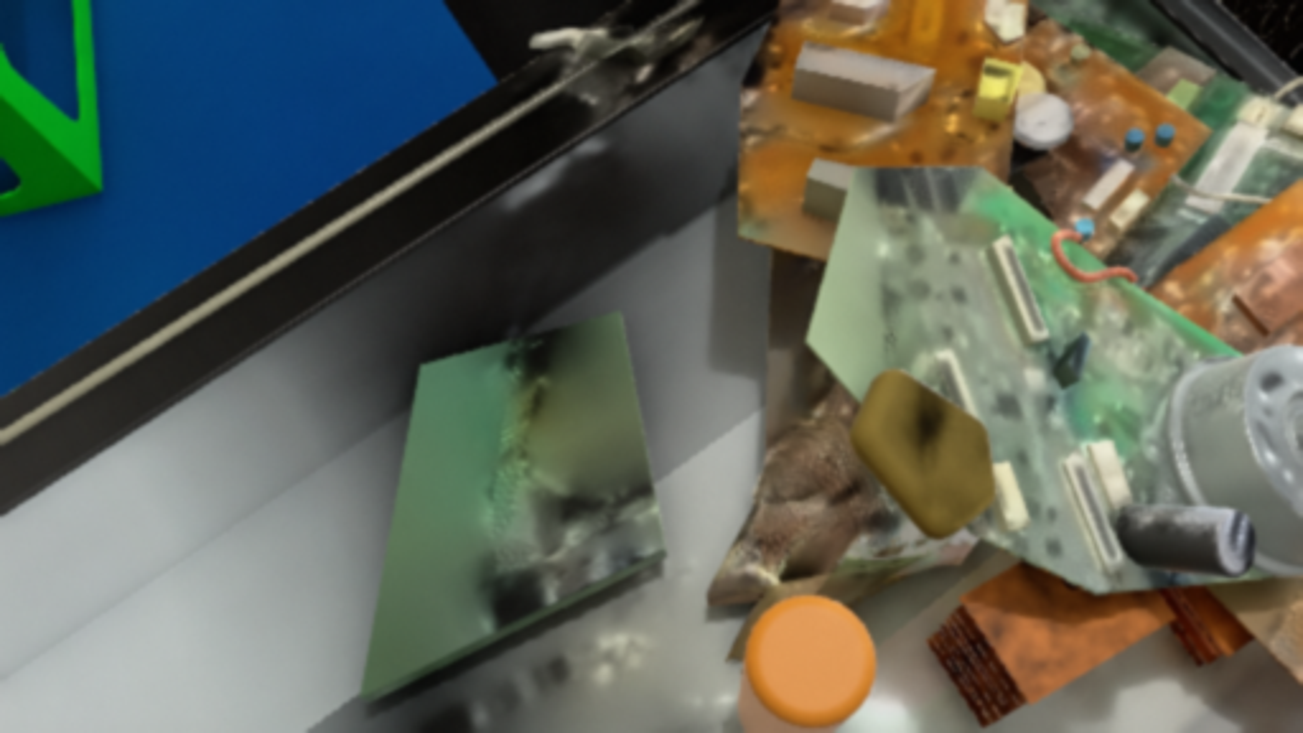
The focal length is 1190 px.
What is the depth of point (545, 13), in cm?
114.3
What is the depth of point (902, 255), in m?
0.42
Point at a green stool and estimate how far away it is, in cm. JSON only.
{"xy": [69, 148], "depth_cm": 106.2}
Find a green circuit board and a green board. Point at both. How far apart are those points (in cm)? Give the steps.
Green circuit board: pixel (1095, 459), depth ≈ 41.0 cm
Green board: pixel (556, 421), depth ≈ 52.6 cm
Offset across the image ≈ 19.5 cm
Depth offset = 52.6 - 41.0 = 11.6 cm
Total distance = √(offset across the image² + depth offset²) = √(19.5² + 11.6²) = 22.7 cm
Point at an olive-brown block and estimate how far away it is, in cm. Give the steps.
Pixel: (917, 418)
Opposite edges: (871, 381), (981, 513)
Size in pixels = √((981 - 871)² + (513 - 381)²) = 172 px
Actual size ≈ 5.4 cm
Depth = focal length · actual size / size in pixels = 1190 · 5.4 / 172 = 37.4 cm
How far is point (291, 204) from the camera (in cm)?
108.0
